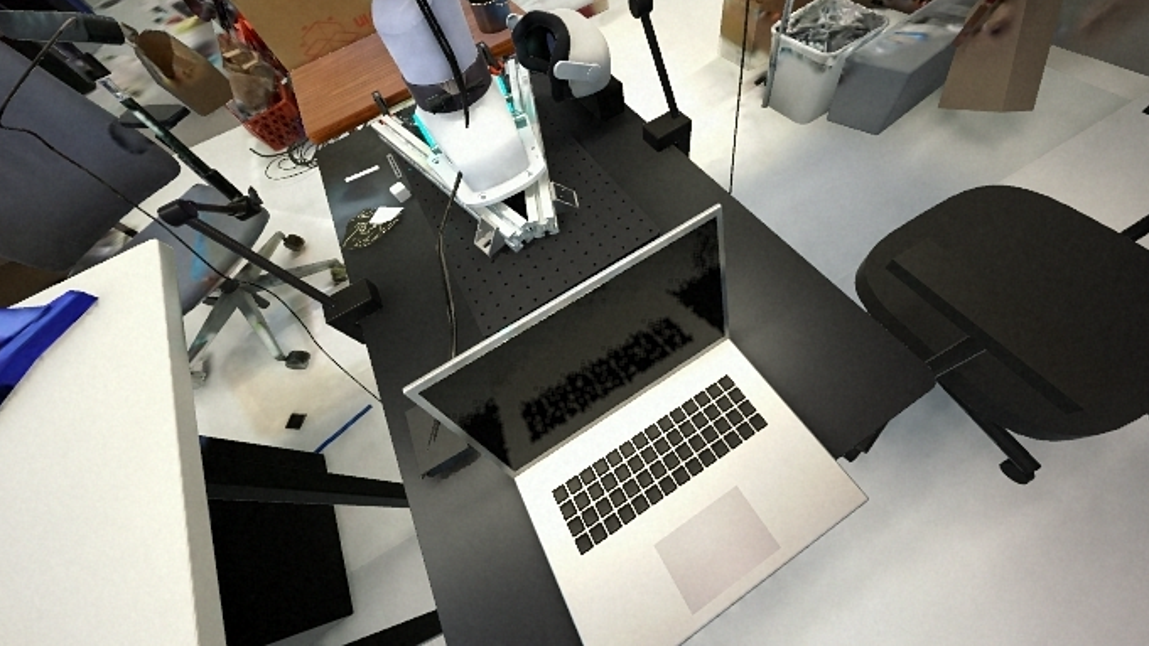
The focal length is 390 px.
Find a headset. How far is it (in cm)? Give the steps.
Pixel: (572, 61)
Edge pixels: (550, 11), (577, 97)
Size in the image = √((577 - 550)² + (97 - 11)²) = 90 px
Physical size ≈ 14.2 cm
Distance = focal length × physical size / size in the image = 390 × 14.2 / 90 = 61.5 cm
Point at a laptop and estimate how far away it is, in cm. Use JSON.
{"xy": [663, 425], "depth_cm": 45.2}
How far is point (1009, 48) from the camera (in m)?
1.228
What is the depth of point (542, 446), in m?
0.437
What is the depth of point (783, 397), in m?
0.463
